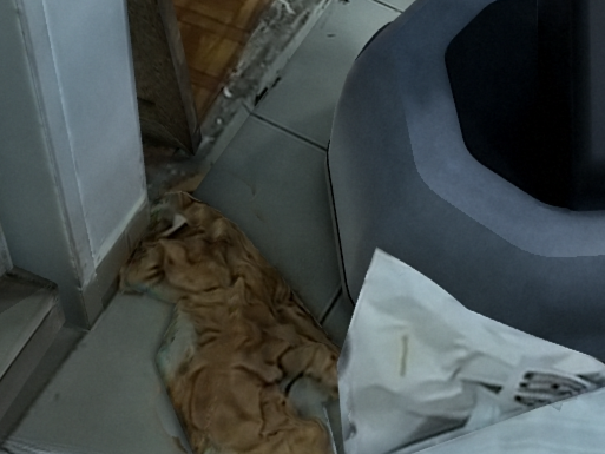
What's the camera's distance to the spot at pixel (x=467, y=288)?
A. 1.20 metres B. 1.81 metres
A.
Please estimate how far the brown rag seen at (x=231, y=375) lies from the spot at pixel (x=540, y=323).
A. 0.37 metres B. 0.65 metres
A.
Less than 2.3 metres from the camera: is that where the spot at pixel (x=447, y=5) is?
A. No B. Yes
B.
